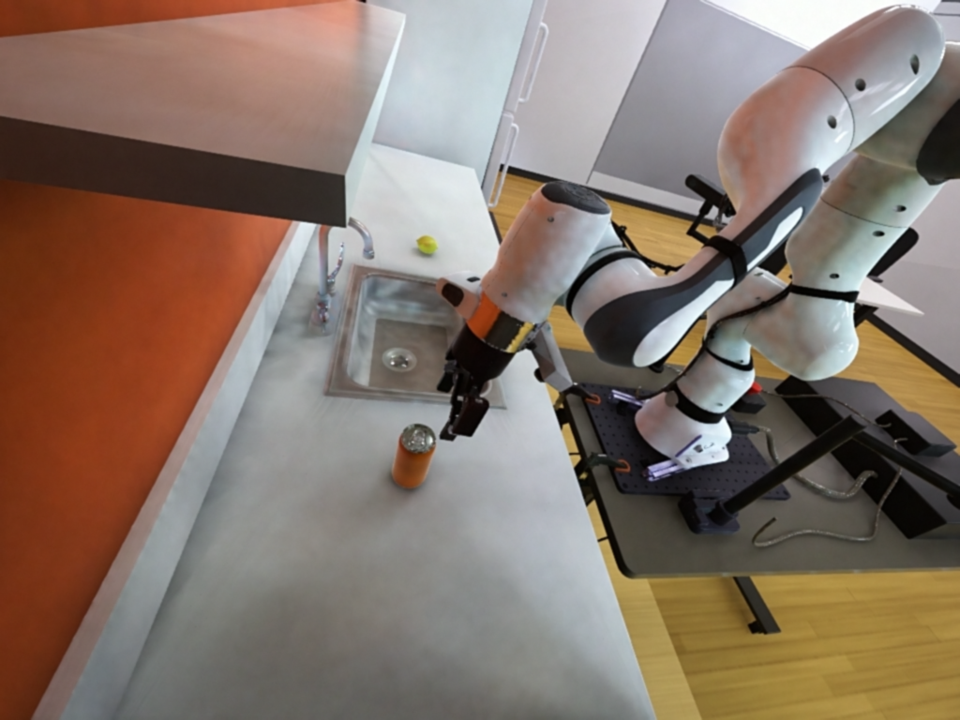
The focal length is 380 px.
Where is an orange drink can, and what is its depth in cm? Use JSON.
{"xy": [419, 458], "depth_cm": 56.3}
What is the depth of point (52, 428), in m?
0.28
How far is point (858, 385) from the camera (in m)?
1.23
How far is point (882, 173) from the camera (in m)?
0.47
